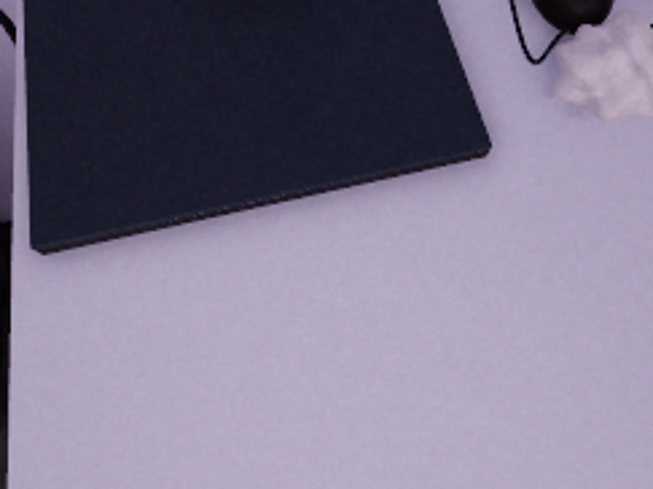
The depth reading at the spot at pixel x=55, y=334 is 31cm.
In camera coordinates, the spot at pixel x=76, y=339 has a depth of 31cm.
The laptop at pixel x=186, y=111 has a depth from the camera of 34cm.
